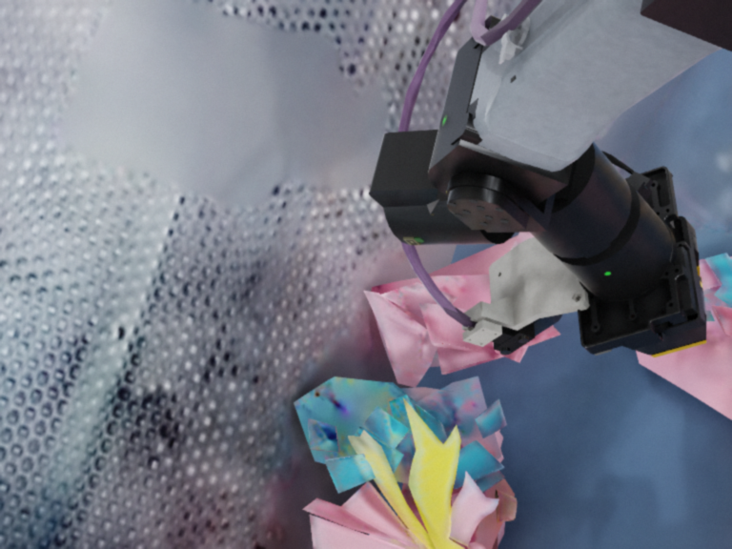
(1) What's the depth to point (500, 227)?
Solution: The depth is 28.9 inches.
(2) Please report the distance between the lens and point (173, 545).
Solution: Roughly 37.1 inches.
(3) whether point (581, 116) is farther from the viewer than point (323, 171)
Return a boolean.
Solution: false
(4) Estimate how far from the lens point (91, 386) is.
Solution: 35.4 inches from the camera.
(5) Along the viewing direction, how far away is point (166, 296)?
Solution: Estimated at 36.9 inches.
(6) How far does the camera sit from point (180, 515)?
Solution: Somewhere near 37.2 inches.
(7) What is the true 3D distance from point (180, 515) to point (323, 171)?
Solution: 9.9 inches or so.
